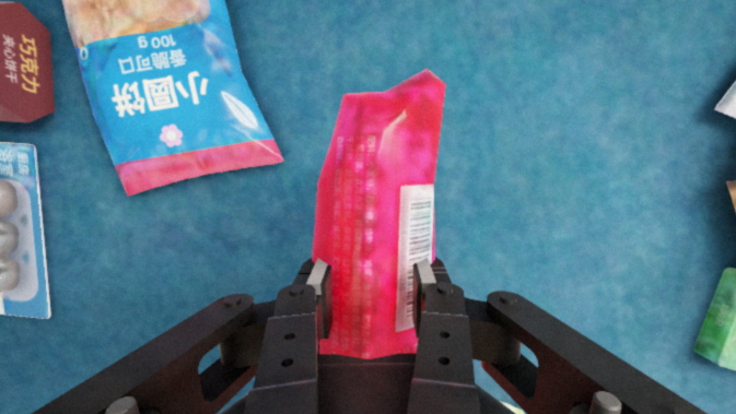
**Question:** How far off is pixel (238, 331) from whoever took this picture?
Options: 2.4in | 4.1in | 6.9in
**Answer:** 4.1in

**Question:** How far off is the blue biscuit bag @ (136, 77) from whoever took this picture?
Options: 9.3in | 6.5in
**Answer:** 9.3in

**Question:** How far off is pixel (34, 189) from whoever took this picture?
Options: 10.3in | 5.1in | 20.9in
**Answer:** 10.3in

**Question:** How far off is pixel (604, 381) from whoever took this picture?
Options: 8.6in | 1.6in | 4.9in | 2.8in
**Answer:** 2.8in

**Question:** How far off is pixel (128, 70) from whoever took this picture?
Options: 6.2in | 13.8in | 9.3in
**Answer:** 9.3in

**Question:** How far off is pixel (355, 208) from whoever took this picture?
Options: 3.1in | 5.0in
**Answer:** 5.0in

